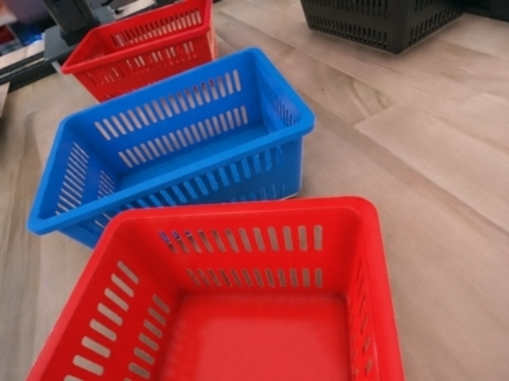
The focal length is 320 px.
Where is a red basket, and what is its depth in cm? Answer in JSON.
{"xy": [313, 330], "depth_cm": 15.0}
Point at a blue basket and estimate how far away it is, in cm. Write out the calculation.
Position in the image: (200, 175)
Edges: (31, 211), (308, 107)
Size in the image = sqrt((308 - 31)^2 + (211 - 107)^2) = 296 px
Actual size ≈ 15.5 cm
Depth = focal length * actual size / size in the image = 320 * 15.5 / 296 = 16.8 cm
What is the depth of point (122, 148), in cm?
25.6
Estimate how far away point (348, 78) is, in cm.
29.3
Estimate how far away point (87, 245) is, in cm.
18.3
